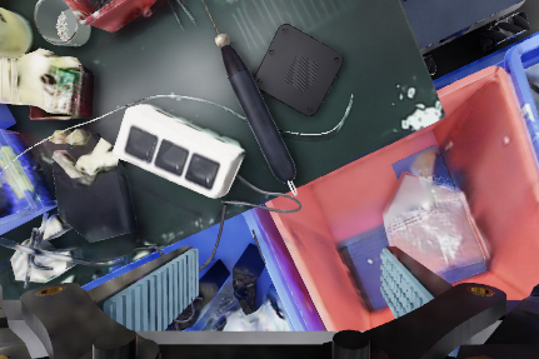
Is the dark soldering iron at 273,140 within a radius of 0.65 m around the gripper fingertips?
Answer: Yes
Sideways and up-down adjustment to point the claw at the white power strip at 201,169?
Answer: 0.149 m left, 0.052 m up
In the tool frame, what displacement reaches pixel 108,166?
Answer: 0.311 m left, 0.056 m up, 0.315 m forward
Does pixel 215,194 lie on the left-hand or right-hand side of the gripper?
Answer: Left
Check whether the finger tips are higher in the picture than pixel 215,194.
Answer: No
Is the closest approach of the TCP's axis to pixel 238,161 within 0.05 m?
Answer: No
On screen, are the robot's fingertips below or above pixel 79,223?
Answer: Below
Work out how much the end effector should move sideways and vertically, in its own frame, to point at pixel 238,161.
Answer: 0.102 m left, 0.063 m up
